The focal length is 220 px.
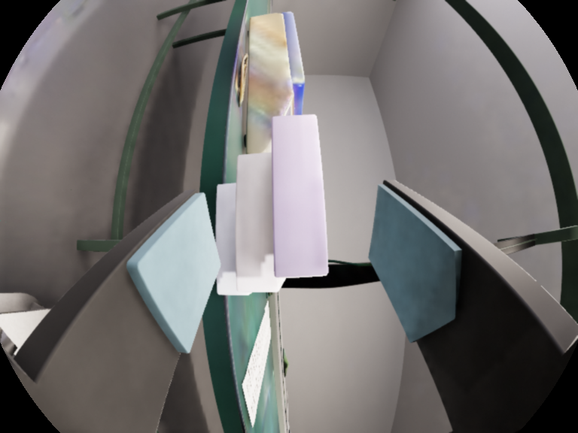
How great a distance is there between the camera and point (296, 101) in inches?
15.05

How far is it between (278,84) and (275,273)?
0.32 metres

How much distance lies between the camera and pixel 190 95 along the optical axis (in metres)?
1.50

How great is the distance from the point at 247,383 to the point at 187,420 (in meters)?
1.56

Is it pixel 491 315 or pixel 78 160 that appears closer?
pixel 491 315

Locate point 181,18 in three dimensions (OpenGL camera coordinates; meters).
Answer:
(-0.644, 1.191, -0.800)

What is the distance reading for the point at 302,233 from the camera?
0.396 ft

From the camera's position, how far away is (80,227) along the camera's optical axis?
0.56 metres

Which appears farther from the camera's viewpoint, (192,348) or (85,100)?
(192,348)

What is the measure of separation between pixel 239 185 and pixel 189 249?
113mm

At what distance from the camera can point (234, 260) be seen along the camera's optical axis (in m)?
0.19

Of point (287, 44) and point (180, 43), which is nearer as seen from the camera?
point (287, 44)

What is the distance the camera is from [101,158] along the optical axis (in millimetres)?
667

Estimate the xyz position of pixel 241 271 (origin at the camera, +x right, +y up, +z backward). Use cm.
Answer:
(-3.3, -3.8, -14.6)

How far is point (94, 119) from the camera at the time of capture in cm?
58.8

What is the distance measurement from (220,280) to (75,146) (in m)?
0.88

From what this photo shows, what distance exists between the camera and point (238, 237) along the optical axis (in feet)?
0.50

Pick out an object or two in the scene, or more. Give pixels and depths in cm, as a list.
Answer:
- white paper sheet [249, 383]: 23.5 cm
- pack [292, 134]: 13.3 cm
- tan rubber bands [241, 86]: 27.7 cm
- blue scale platform [297, 76]: 31.3 cm
